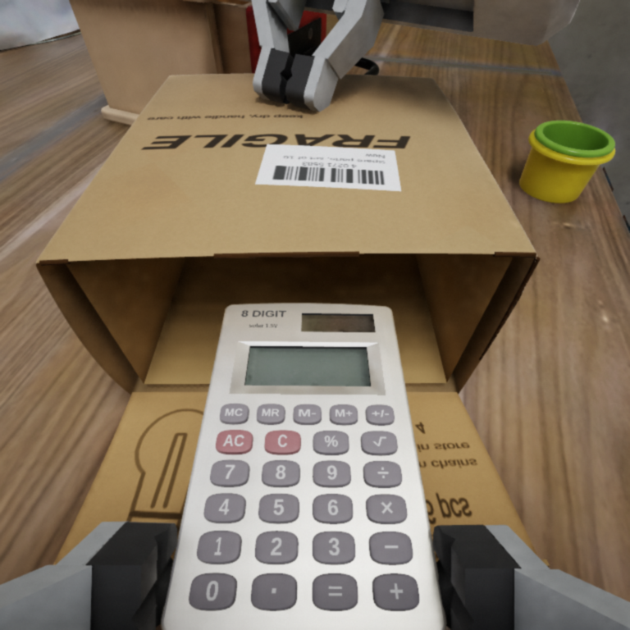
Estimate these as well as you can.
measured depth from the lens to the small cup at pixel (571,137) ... 28.4 cm
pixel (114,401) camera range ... 17.8 cm
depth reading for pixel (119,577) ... 6.5 cm
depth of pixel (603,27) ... 58.4 cm
